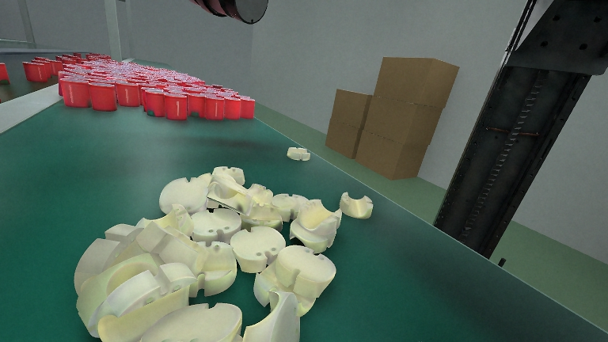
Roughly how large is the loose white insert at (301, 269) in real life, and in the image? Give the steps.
Physical span: about 2.6 cm
Edges: (277, 257), (329, 283)
Span in the image = sqrt((329 - 277)^2 + (283 - 257)^2) = 58 px
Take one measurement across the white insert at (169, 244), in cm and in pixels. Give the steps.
Physical span: about 2.8 cm
Edges: (144, 228), (202, 266)
Span in the image = sqrt((202 - 144)^2 + (266 - 228)^2) = 69 px
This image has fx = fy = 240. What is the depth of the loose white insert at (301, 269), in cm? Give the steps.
Distance = focal length * physical span / span in the image = 240 * 2.6 / 58 = 10.8 cm
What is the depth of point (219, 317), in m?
0.077
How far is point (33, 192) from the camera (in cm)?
14.3
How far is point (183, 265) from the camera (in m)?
0.084
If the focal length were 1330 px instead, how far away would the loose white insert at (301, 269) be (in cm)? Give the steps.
Distance = focal length * physical span / span in the image = 1330 * 2.6 / 58 = 59.6 cm
